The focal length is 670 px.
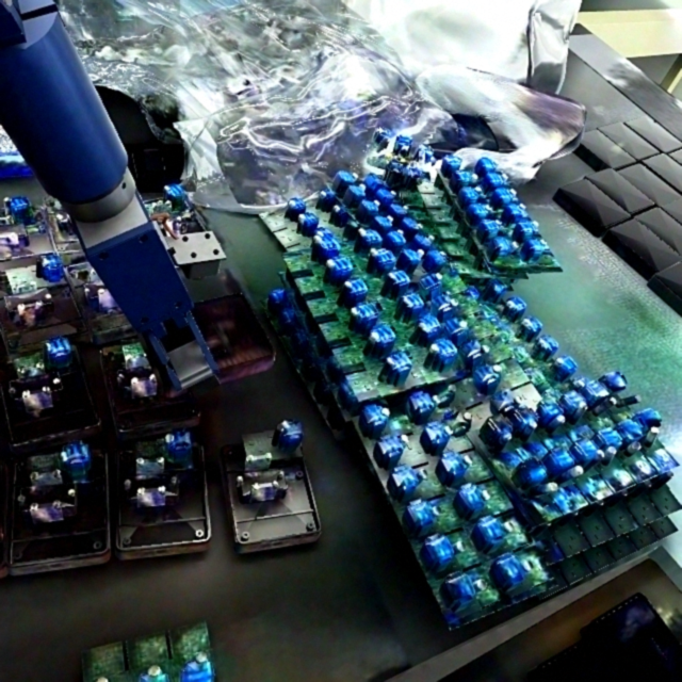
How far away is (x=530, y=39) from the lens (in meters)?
0.947

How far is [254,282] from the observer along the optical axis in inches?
29.60

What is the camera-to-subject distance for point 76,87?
0.310 m

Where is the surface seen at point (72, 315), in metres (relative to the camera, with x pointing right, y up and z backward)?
(-0.259, 0.024, -0.651)

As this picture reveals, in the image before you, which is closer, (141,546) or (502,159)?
(141,546)

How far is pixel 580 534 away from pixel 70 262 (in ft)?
1.839

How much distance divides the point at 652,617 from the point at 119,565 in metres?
0.469

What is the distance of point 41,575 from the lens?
1.666 ft

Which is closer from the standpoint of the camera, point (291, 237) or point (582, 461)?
point (582, 461)

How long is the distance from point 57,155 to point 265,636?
380mm

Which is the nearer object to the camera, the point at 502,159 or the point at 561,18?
the point at 502,159

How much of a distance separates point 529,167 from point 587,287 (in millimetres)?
179

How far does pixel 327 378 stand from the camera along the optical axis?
597mm

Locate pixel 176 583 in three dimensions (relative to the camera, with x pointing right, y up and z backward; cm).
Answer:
(-12.9, -19.0, -52.7)

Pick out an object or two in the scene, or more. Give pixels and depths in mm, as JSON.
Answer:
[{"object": "panel", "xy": [566, 474], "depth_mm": 543}]

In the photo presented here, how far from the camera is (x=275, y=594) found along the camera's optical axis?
540 millimetres

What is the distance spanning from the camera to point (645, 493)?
0.624 meters

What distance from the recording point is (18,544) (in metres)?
0.507
